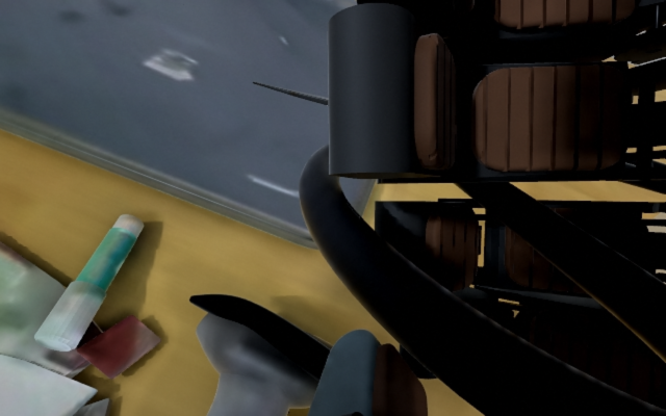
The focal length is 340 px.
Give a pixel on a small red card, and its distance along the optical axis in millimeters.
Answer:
[109, 349], 223 millimeters

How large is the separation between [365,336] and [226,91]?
35.8 cm

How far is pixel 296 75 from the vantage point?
0.41 meters

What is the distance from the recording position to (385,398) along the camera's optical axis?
0.212 ft

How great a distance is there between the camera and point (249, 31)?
0.45 meters

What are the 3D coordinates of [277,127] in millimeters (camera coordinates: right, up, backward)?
(-57, 83, -355)

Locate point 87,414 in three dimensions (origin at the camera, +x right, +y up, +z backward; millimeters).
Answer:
(-147, -124, -206)

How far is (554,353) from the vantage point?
0.08 meters

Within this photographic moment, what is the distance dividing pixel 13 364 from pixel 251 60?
35.5 centimetres

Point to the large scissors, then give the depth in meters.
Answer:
[545,385], 0.027 meters

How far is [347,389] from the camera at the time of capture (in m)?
0.07

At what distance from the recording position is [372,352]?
7.5 centimetres

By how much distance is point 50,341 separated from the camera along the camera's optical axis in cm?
20.5

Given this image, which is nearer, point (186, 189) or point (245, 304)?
point (245, 304)

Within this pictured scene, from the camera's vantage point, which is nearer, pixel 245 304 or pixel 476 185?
pixel 476 185

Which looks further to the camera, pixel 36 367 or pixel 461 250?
pixel 36 367

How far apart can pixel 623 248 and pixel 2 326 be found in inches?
12.65

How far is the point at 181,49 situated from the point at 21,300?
1.005ft

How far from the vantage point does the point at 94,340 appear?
22.2cm
